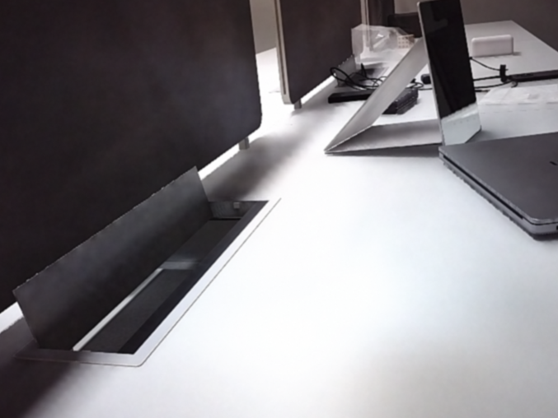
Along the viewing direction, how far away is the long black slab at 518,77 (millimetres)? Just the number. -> 1470
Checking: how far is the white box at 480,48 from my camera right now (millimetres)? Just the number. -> 2010
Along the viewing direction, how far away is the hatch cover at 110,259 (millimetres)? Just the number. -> 607
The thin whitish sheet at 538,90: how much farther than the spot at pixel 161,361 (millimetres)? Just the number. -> 866
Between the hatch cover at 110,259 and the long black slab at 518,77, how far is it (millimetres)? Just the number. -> 1212
